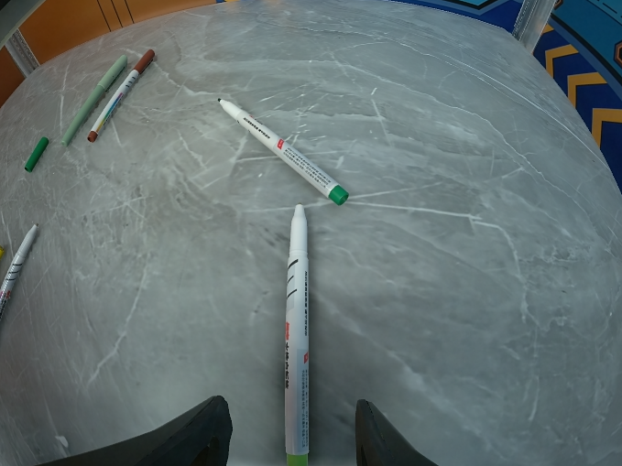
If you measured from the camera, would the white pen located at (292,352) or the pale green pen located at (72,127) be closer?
The white pen
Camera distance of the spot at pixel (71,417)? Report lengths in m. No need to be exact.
0.10 metres
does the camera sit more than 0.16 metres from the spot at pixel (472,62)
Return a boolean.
True
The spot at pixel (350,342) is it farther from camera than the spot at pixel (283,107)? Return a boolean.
False
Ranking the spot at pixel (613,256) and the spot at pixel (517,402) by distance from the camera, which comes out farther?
The spot at pixel (613,256)
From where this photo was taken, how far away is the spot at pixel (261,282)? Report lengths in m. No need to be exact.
0.14 metres
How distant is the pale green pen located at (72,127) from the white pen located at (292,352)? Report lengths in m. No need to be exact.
0.29 metres
